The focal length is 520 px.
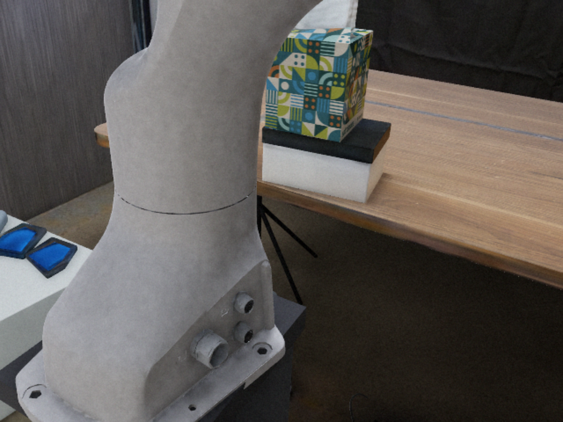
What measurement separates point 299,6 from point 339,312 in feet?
5.357

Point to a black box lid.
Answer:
(362, 138)

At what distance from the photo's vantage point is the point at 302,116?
70.4cm

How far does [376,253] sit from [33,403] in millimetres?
1888

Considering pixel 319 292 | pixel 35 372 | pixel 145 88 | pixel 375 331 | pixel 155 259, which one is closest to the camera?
pixel 145 88

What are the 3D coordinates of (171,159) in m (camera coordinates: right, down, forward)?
(-0.073, -0.034, 0.344)

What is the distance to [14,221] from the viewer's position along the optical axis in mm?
1698

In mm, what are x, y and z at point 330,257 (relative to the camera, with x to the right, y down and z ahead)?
(200, 190, 2141)

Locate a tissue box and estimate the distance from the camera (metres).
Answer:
[320,80], 0.672 metres

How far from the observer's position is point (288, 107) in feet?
2.319

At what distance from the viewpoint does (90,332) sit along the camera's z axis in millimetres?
359

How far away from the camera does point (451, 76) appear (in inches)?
50.75

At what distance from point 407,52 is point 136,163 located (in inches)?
43.81

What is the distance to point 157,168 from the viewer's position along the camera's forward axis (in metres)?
0.348

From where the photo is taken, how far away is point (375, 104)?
1.121m

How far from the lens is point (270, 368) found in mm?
450

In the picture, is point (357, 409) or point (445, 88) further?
point (357, 409)

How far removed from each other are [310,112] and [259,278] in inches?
13.33

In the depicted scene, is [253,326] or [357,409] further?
[357,409]
